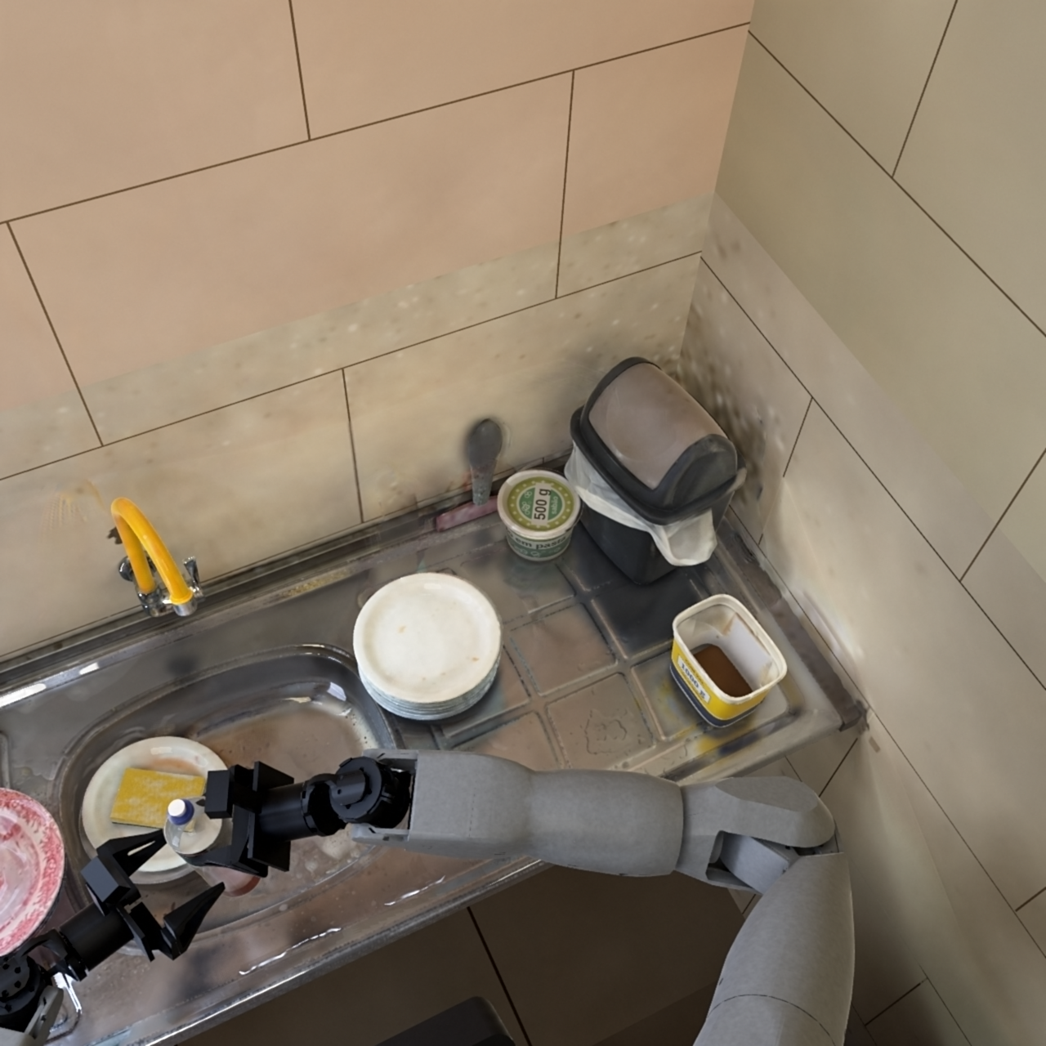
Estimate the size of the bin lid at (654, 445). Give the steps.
True size: about 22.7 cm
Opposite edges: (595, 386), (712, 503)
Apparent size = sqrt((712 - 595)^2 + (503 - 386)^2) = 165 px
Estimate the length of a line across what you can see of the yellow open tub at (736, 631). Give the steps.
True size: about 16.5 cm
Opposite edges: (685, 609), (757, 706)
Apparent size = sqrt((757 - 685)^2 + (706 - 609)^2) = 121 px
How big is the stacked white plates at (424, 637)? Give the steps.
True size: about 19.6 cm
Opposite edges: (354, 637), (500, 637)
Apparent size = 500 - 354 = 146 px
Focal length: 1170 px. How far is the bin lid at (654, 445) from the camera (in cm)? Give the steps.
Depth = focal length * true size / apparent size = 1170 * 22.7 / 165 = 161.0 cm
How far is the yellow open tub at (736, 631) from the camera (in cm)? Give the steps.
Depth = focal length * true size / apparent size = 1170 * 16.5 / 121 = 159.5 cm
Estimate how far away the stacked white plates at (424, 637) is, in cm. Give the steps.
Depth = focal length * true size / apparent size = 1170 * 19.6 / 146 = 157.1 cm
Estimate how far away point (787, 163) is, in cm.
135.0
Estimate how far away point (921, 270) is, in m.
1.201
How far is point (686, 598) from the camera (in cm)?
174.8
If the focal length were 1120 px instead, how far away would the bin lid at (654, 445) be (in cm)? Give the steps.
Depth = focal length * true size / apparent size = 1120 * 22.7 / 165 = 154.1 cm
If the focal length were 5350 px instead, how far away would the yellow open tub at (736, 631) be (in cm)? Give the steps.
Depth = focal length * true size / apparent size = 5350 * 16.5 / 121 = 729.5 cm
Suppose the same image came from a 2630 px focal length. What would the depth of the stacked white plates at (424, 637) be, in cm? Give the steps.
Depth = focal length * true size / apparent size = 2630 * 19.6 / 146 = 353.1 cm
